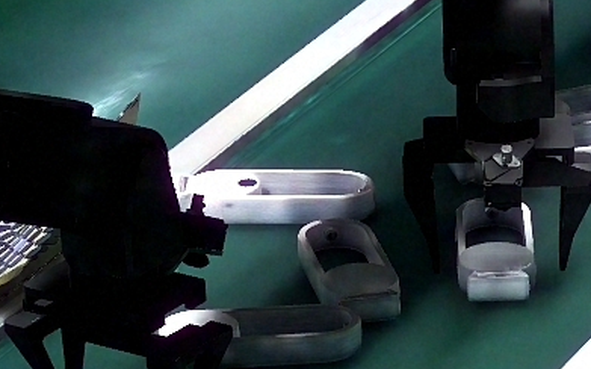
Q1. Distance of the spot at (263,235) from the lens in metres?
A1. 3.30 meters.

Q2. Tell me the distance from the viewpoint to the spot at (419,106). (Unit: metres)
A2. 3.52 meters.

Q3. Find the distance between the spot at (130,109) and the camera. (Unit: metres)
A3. 3.29 meters.

